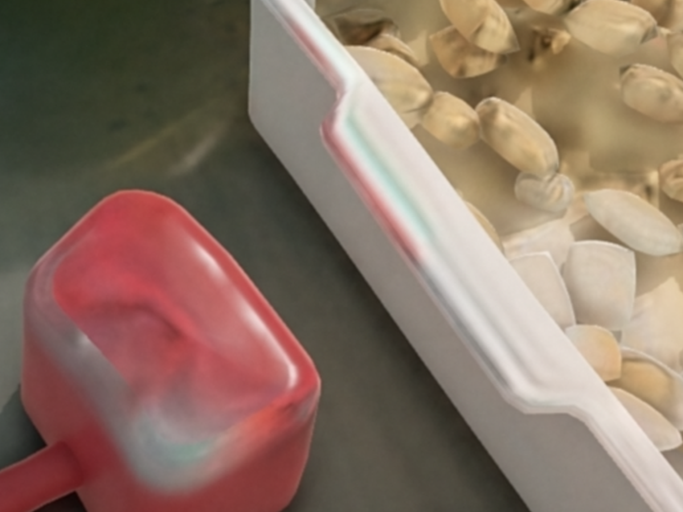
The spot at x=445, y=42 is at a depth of forty-four centimetres.
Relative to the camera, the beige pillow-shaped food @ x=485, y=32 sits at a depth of forty-two centimetres.
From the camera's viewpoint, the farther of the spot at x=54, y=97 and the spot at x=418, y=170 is the spot at x=54, y=97.
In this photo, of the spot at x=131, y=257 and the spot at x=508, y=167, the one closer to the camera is the spot at x=131, y=257.
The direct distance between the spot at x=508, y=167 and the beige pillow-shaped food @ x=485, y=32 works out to five centimetres.
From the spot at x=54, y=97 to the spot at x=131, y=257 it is fifteen centimetres.
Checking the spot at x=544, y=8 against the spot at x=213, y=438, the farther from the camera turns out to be the spot at x=544, y=8.
